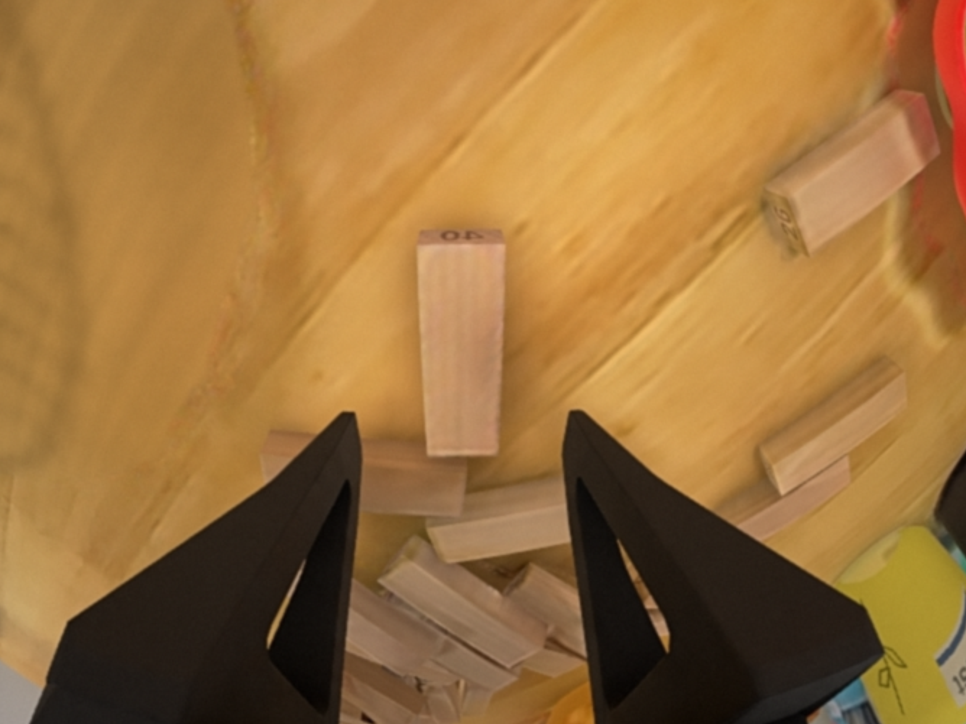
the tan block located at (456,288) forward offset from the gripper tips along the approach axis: 30 millimeters
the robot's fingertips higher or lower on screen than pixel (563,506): higher
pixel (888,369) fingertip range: 166 millimeters
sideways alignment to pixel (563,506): right 33 millimeters
